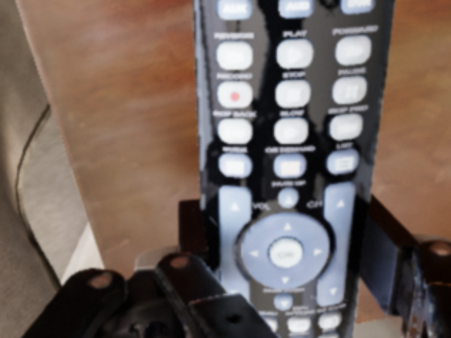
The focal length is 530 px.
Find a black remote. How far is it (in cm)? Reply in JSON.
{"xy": [286, 6], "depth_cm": 12.1}
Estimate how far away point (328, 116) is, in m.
0.134
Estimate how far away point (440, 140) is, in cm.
29.9
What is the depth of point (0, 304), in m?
0.286
